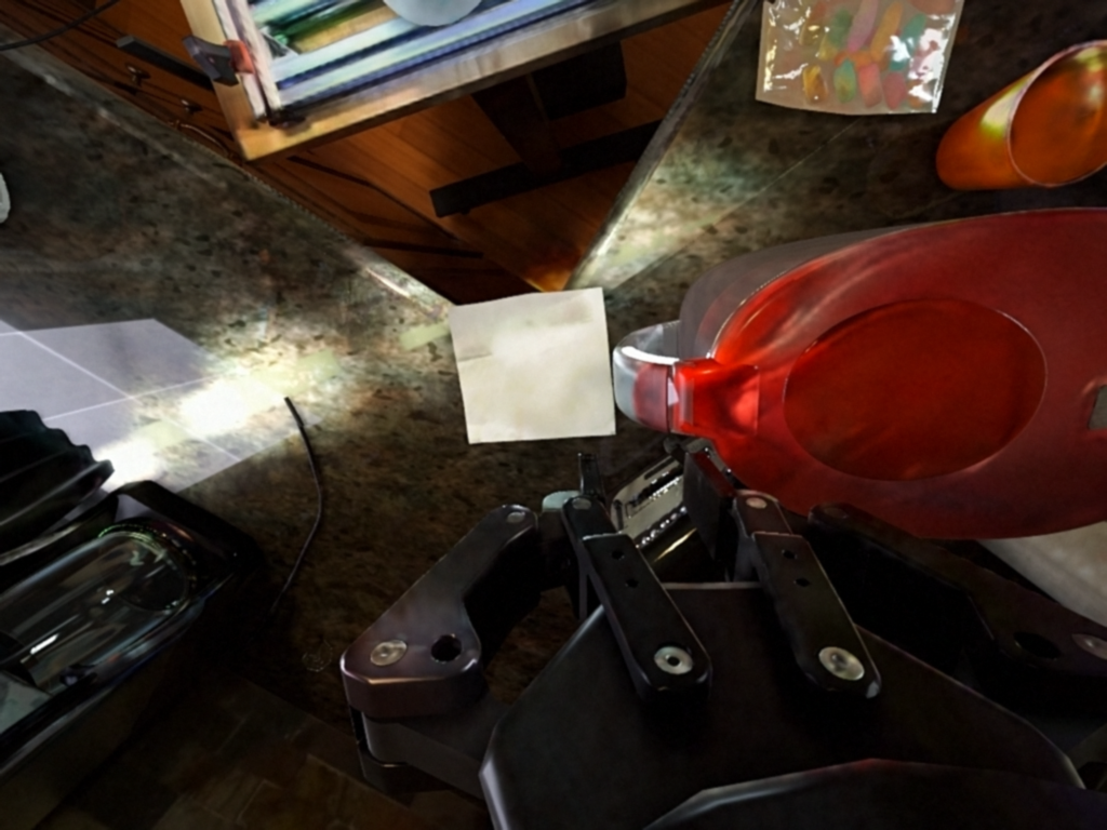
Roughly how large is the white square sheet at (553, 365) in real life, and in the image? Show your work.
Real size ≈ 16.0 cm
Endpoints: (459, 375), (609, 360)
Size in the image = √((609 − 459)² + (375 − 360)²) = 151 px
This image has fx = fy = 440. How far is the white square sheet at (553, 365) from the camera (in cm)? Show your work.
Depth = focal length × real size / size in the image = 440 × 16.0 / 151 = 46.6 cm
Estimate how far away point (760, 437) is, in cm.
19.8
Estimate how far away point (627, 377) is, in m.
0.230
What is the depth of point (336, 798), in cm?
60.5
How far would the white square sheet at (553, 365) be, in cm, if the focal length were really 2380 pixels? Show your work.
Depth = focal length × real size / size in the image = 2380 × 16.0 / 151 = 252.2 cm
